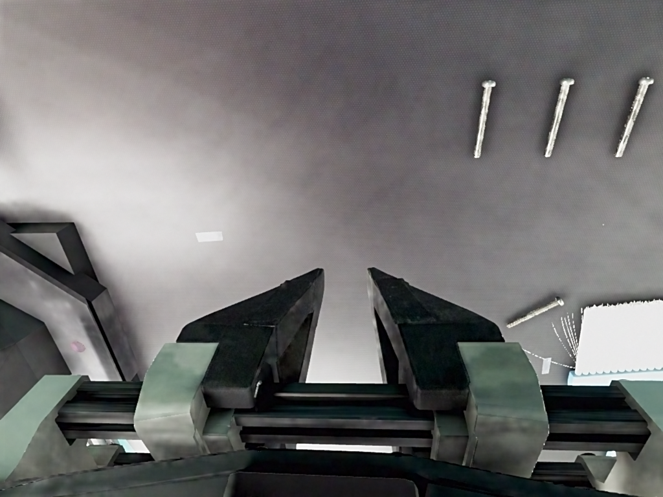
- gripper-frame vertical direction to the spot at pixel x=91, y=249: Down.
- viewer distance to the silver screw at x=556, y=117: 20.3cm.
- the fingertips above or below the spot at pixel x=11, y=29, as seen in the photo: Below.
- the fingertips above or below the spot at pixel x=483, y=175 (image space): Below.
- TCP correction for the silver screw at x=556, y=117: 11.7cm to the right, then 5.9cm up.
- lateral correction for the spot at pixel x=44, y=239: Left.
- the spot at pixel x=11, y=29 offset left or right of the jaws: 19.2cm to the left.
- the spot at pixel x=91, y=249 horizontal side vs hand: Left.
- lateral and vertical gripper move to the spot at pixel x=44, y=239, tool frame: 20.7cm to the left, then 2.2cm down.
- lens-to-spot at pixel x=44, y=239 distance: 24.6cm.
